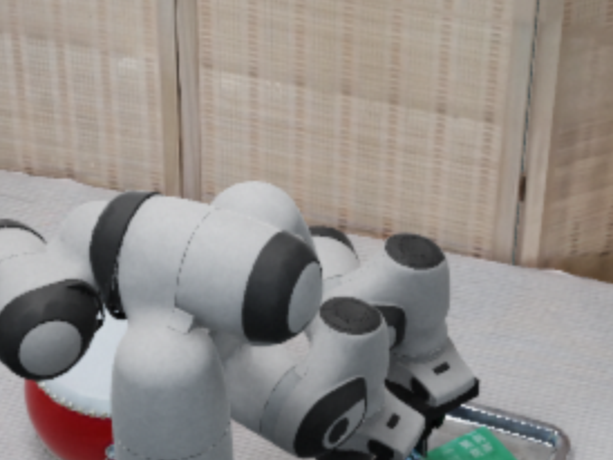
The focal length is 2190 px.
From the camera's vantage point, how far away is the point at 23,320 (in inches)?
88.38

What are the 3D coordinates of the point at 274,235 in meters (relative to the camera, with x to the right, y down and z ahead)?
(-0.029, 0.005, 1.961)

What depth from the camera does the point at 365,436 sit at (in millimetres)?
2420

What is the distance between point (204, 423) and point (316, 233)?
2.046ft

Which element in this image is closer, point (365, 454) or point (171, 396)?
point (171, 396)

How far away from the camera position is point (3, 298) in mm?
2273

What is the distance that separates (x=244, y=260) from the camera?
1.95 metres

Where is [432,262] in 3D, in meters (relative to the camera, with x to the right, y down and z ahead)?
(0.144, 0.037, 2.493)

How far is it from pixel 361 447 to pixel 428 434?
28.4 centimetres

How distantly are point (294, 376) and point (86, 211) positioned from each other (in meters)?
0.28

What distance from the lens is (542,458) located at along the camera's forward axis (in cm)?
274.8

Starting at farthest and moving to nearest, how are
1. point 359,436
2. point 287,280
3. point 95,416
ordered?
point 95,416 → point 359,436 → point 287,280

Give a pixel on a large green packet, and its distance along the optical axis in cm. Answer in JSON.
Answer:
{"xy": [475, 458], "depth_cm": 273.8}

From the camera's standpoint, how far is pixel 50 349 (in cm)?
225.5

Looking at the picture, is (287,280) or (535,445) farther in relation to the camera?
(535,445)

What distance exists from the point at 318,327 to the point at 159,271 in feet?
1.35

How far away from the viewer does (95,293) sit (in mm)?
2292

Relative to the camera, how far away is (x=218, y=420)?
6.548 feet
